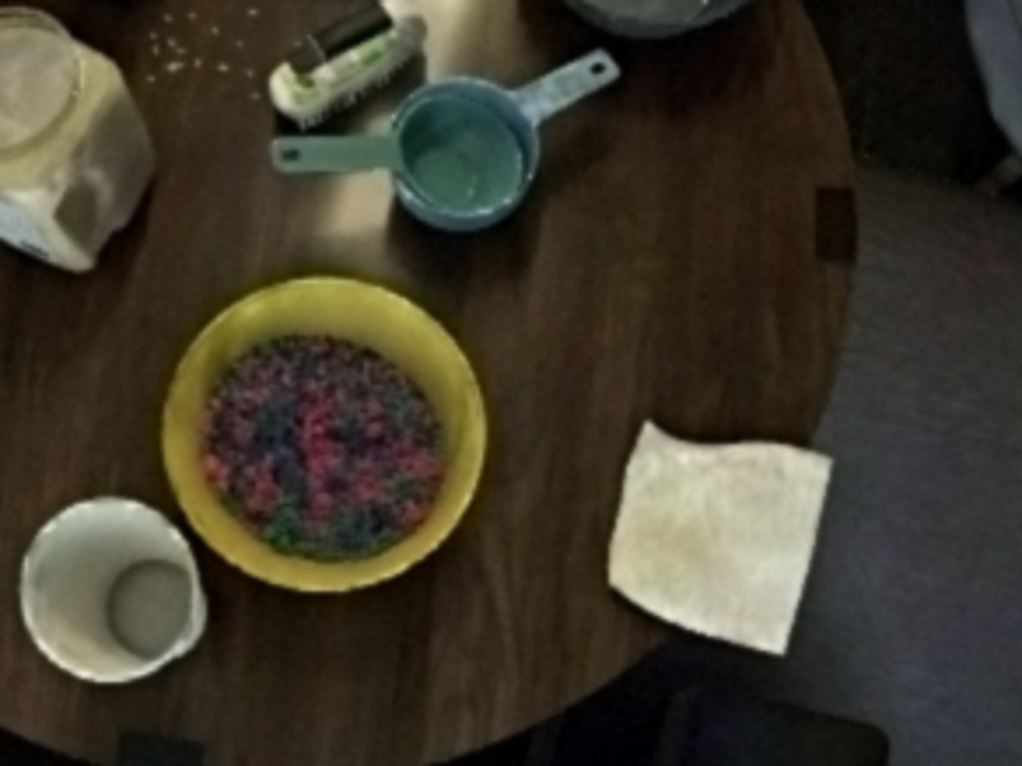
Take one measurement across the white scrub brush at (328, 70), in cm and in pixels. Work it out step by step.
Actual size: about 10.5 cm
Edges: (273, 101), (423, 20)
Size in pixels = sqrt((423 - 273)^2 + (101 - 20)^2) = 170 px
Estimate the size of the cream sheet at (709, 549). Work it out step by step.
Actual size: about 11.3 cm
Edges: (690, 629), (736, 444)
Size in pixels = sqrt((736 - 690)^2 + (629 - 444)^2) = 191 px
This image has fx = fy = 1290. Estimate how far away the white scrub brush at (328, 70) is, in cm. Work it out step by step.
Depth = focal length * actual size / size in pixels = 1290 * 10.5 / 170 = 79.7 cm
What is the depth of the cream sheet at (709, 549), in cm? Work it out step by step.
Depth = focal length * actual size / size in pixels = 1290 * 11.3 / 191 = 76.3 cm
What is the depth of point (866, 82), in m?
2.082
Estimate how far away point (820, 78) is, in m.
0.846
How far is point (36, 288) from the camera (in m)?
0.769
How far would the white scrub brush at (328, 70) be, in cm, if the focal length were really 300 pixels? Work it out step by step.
Depth = focal length * actual size / size in pixels = 300 * 10.5 / 170 = 18.5 cm
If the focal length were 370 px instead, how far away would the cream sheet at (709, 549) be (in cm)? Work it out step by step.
Depth = focal length * actual size / size in pixels = 370 * 11.3 / 191 = 21.9 cm
